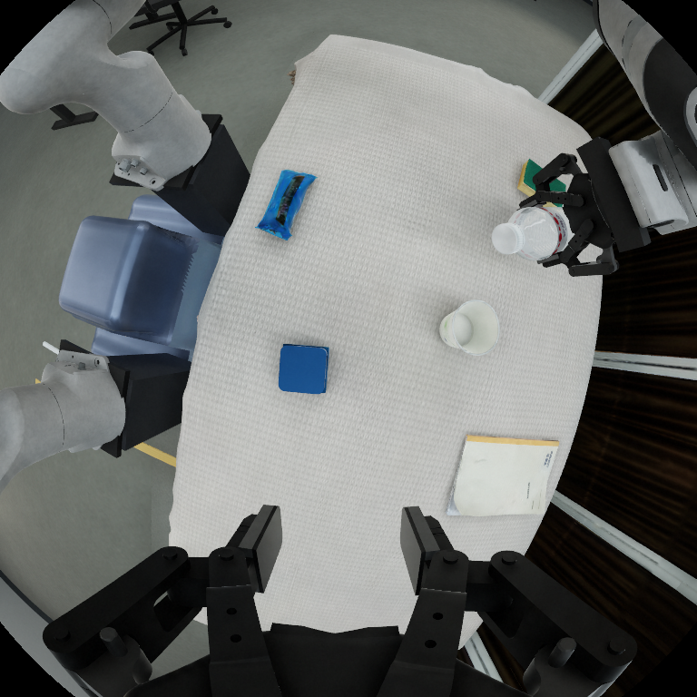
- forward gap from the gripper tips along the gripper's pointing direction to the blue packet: 28.7 cm
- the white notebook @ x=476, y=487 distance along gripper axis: 32.5 cm
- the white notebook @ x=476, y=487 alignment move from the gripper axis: 21.7 cm right, 14.8 cm down
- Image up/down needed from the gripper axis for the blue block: up
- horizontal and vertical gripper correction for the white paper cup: 18.6 cm right, 11.7 cm up
